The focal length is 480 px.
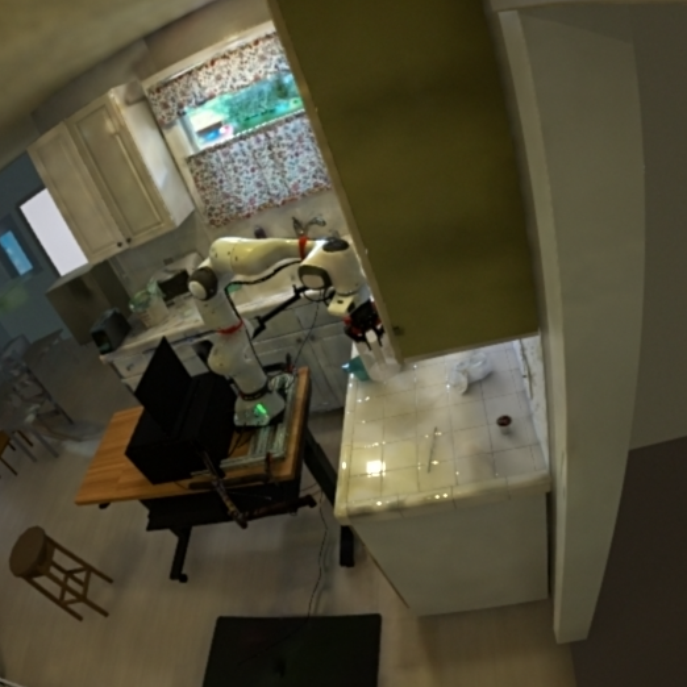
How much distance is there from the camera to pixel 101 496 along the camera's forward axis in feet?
6.37

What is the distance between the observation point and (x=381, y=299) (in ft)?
2.98

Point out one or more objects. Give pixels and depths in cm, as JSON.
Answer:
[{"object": "wall cupboard door", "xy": [150, 216], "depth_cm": 257.8}]

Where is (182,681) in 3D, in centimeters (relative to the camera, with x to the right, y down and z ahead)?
(-87.1, 166.2, 189.8)

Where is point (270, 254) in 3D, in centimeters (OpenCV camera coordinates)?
(-21.7, -26.2, 138.5)

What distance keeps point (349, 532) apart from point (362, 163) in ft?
6.27

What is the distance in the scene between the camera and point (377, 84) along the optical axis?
0.66m

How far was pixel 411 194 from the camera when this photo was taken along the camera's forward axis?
30.39 inches

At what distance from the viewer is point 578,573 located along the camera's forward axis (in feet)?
3.55

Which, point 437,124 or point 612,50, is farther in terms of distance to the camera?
point 437,124

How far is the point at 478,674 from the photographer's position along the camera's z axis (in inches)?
60.45

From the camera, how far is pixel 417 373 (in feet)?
5.54

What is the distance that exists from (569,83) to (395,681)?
207.4 cm

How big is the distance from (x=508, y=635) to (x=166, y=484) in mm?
1563

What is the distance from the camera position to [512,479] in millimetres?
1205

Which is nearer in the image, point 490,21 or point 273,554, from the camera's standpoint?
point 490,21

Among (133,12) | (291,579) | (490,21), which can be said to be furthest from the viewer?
(291,579)

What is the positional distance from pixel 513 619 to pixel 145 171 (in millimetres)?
2879
